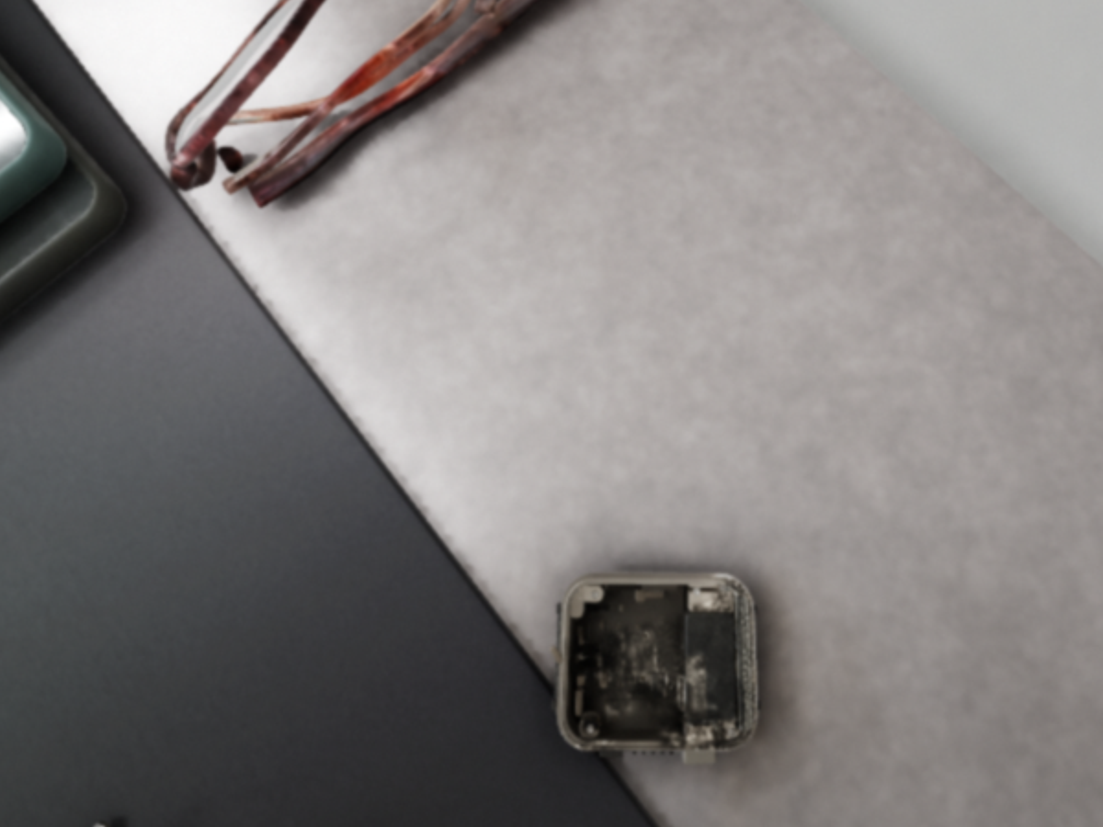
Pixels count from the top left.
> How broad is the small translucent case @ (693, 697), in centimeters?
About 4.4 centimeters
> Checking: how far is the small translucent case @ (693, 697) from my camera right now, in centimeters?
About 12.7 centimeters
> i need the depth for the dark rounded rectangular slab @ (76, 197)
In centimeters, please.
About 15.2 centimeters
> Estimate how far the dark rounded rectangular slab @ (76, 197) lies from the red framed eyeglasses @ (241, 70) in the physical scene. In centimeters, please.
About 5.7 centimeters
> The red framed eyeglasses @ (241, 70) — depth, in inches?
About 5.7 inches
